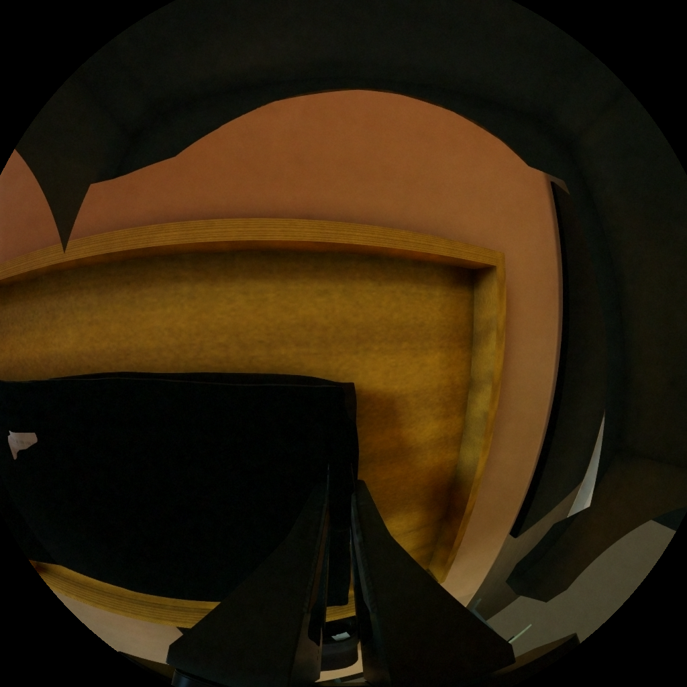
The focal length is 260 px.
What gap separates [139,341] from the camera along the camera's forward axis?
8.6 cm

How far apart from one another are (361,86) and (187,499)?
132 millimetres

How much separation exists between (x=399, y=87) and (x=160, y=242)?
0.091 m

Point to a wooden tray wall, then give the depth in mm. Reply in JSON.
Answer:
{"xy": [484, 351], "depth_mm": 126}

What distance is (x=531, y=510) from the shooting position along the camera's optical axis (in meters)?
0.264

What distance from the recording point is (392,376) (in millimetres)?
121

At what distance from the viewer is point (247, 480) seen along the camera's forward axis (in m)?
0.088

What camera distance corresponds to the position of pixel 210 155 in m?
0.090

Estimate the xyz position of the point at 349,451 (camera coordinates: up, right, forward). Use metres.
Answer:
(-0.038, 0.002, 0.088)

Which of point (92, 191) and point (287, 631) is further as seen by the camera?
point (92, 191)

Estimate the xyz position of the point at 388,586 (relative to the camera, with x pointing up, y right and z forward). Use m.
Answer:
(-0.049, 0.009, 0.037)

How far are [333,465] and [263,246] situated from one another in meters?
0.082

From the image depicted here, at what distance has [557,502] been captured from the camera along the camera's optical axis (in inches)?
11.92

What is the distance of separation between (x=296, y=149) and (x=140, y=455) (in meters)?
0.155

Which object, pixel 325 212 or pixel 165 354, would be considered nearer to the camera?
pixel 165 354

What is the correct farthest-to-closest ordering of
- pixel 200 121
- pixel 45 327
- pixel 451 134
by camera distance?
pixel 451 134 → pixel 45 327 → pixel 200 121

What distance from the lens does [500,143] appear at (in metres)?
0.140

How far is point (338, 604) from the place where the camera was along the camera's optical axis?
108 millimetres
